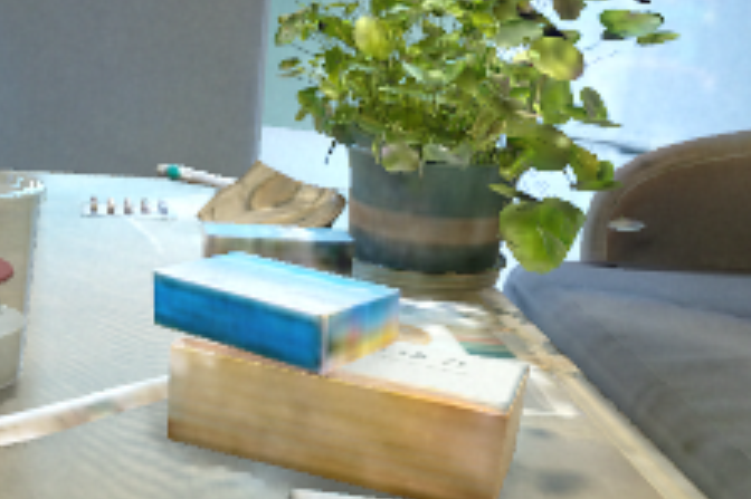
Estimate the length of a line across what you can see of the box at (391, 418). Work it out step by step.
Real size ≈ 16.6 cm
Edge pixels: (168, 374), (515, 443)
Size in pixels = √((515 - 168)² + (443 - 374)²) = 354 px
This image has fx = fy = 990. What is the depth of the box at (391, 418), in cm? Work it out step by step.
Depth = focal length · real size / size in pixels = 990 · 16.6 / 354 = 46.4 cm
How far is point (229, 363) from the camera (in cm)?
46.9
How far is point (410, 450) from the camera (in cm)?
44.8
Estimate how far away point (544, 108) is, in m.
0.804
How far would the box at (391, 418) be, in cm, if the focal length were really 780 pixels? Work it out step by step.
Depth = focal length · real size / size in pixels = 780 · 16.6 / 354 = 36.6 cm
